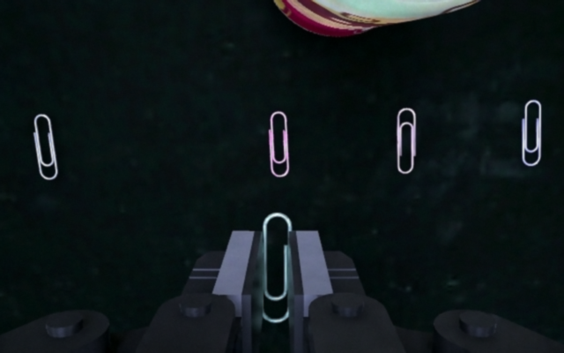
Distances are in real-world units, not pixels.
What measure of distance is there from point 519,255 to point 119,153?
0.592 ft

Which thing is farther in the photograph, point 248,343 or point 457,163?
point 457,163

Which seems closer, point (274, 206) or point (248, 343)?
point (248, 343)

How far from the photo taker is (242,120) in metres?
0.226

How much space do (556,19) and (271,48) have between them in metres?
0.115

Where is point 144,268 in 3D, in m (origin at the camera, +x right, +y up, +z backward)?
(-0.061, -0.041, -0.241)

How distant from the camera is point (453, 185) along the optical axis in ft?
0.763

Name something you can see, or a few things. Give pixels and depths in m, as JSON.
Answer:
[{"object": "pink paper clip", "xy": [272, 146], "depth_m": 0.227}, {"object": "white paper clip", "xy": [36, 135], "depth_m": 0.225}]

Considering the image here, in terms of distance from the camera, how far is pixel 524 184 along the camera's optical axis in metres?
0.232

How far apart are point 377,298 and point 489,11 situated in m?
0.131

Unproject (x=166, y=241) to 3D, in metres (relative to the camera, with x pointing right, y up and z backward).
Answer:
(-0.051, -0.029, -0.238)

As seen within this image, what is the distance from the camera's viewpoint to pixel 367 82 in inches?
8.76

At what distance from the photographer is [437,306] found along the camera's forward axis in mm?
245

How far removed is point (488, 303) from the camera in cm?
24.5

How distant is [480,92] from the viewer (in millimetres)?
224

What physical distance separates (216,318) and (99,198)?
0.550 feet

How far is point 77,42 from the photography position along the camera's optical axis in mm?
218

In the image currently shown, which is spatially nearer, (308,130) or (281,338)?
(308,130)
